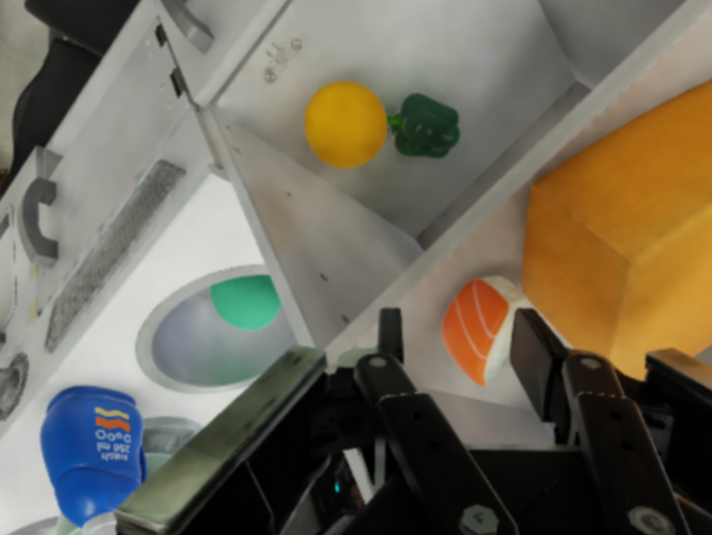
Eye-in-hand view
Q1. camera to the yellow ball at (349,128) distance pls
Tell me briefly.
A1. Measured from the camera, the yellow ball at (349,128) is 35.4 cm away.

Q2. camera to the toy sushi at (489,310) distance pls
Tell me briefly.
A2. Measured from the camera, the toy sushi at (489,310) is 19.8 cm away.

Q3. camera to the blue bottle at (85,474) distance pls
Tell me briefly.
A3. Measured from the camera, the blue bottle at (85,474) is 33.8 cm away.

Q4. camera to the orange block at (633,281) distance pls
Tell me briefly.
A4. Measured from the camera, the orange block at (633,281) is 15.6 cm away.

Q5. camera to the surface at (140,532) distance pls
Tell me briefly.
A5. Measured from the camera, the surface at (140,532) is 7.3 cm away.

